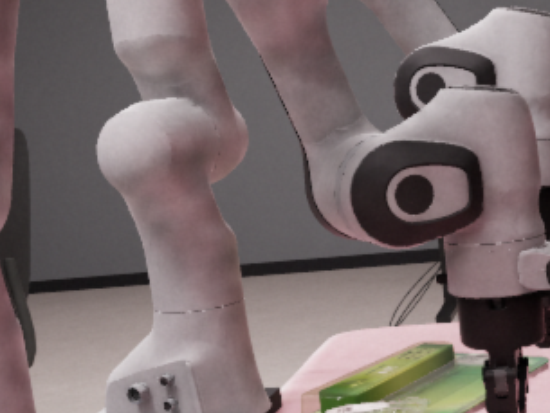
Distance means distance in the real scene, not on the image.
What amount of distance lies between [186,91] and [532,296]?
56.2 cm

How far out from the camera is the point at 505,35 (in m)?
1.14

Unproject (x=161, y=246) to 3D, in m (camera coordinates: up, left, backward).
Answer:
(-0.046, 0.132, -1.344)

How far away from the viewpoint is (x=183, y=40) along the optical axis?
4.357 feet

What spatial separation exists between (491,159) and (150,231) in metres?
0.51

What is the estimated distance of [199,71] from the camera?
136.7 cm

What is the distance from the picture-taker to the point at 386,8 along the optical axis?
129.3 centimetres

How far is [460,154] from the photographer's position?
936 mm

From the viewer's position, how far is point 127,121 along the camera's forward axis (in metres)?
1.27

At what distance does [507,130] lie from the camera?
0.95m

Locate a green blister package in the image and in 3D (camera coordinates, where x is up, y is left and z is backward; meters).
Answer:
[419, 406], at (-0.229, -0.165, -1.299)

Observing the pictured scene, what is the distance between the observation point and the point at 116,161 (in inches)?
50.07

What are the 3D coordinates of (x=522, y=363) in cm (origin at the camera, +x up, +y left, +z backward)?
(-14.0, -22.1, -101.4)
